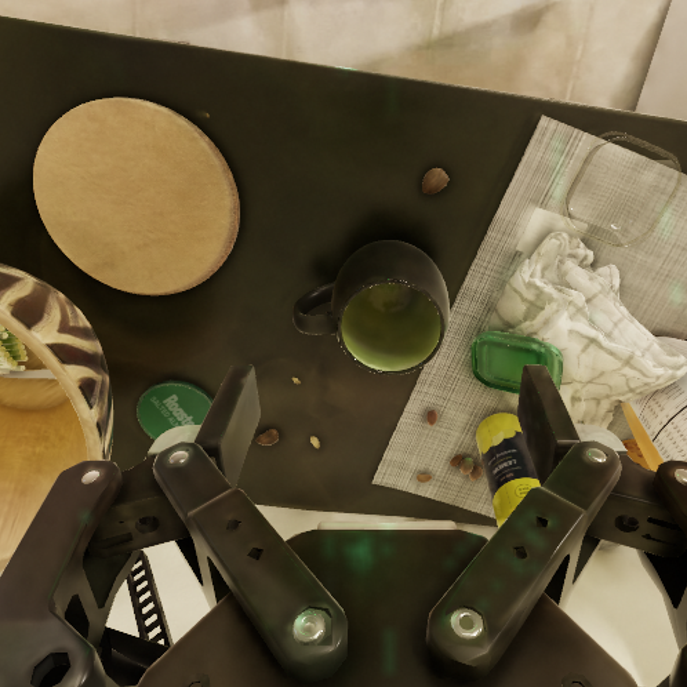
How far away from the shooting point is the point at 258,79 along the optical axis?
1.455ft

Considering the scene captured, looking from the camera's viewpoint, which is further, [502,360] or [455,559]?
[502,360]

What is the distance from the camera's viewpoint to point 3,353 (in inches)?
21.05

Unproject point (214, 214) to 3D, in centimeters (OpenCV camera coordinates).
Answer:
(-11.7, -12.2, 49.6)

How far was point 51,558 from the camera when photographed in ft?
0.37

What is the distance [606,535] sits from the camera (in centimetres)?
13.1

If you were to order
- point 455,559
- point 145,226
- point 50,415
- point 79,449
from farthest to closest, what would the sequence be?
point 50,415 → point 79,449 → point 145,226 → point 455,559

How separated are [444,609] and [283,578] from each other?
2.9 cm

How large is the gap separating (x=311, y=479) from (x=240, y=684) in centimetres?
57.7

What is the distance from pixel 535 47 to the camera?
3.403ft

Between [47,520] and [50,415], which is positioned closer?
[47,520]

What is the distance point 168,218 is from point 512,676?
48.3 centimetres

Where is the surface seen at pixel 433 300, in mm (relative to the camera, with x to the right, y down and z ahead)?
(72, -36, 416)

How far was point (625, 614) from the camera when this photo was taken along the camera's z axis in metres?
0.60

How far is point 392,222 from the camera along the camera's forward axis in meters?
0.50

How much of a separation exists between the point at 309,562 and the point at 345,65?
1.16 meters

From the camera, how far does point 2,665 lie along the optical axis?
0.10m
